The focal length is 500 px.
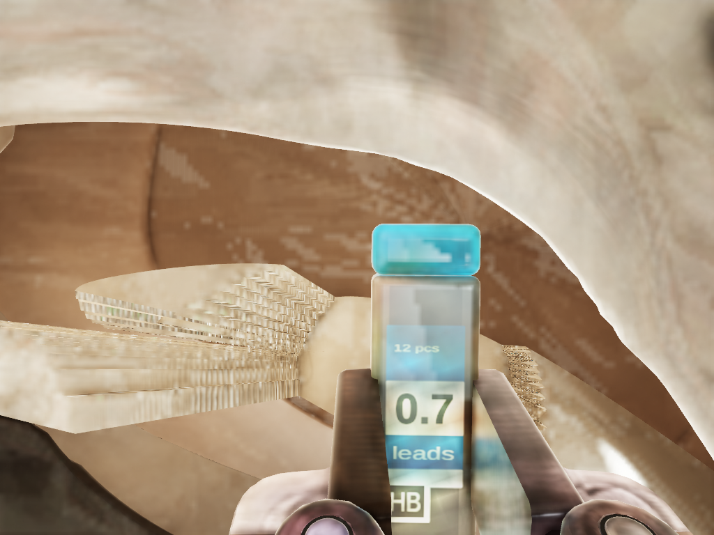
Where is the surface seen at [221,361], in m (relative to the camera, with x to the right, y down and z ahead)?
(-0.031, 0.021, 0.113)

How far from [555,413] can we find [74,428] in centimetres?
10.6

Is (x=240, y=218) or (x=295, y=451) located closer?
(x=295, y=451)

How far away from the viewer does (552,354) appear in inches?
9.06

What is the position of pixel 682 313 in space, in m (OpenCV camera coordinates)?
(0.040, 0.006, 0.061)

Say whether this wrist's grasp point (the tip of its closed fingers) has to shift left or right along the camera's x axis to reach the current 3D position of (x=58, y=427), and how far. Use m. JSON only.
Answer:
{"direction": "left", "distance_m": 0.051}

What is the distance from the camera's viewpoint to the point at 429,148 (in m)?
0.083

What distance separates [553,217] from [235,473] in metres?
0.114

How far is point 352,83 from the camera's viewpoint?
0.067m

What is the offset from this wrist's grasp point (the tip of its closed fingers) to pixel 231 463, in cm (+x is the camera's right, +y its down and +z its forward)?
(-4.9, 3.1, 5.2)

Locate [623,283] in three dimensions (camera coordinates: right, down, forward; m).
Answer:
(0.038, 0.002, 0.070)

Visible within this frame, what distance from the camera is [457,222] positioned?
224 mm

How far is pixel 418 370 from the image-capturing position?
86 millimetres

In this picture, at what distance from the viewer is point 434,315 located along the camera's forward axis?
85 millimetres

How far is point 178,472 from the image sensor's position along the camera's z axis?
0.131 meters

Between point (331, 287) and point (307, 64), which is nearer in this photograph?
point (307, 64)

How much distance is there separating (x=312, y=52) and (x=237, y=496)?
12.2cm

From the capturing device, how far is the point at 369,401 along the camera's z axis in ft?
0.258

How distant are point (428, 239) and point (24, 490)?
6.9cm

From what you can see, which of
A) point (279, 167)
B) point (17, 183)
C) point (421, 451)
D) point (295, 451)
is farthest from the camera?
point (279, 167)

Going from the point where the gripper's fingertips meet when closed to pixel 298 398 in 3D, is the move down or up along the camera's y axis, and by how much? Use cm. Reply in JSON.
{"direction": "down", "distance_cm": 3.1}

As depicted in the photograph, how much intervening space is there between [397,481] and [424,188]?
0.497 ft

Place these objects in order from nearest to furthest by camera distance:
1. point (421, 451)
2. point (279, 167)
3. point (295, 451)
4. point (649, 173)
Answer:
1. point (649, 173)
2. point (421, 451)
3. point (295, 451)
4. point (279, 167)

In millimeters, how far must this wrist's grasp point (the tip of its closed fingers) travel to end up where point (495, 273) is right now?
145

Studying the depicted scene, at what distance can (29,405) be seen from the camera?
6.4 centimetres

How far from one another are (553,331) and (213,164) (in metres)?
0.168

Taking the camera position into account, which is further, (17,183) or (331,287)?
(331,287)
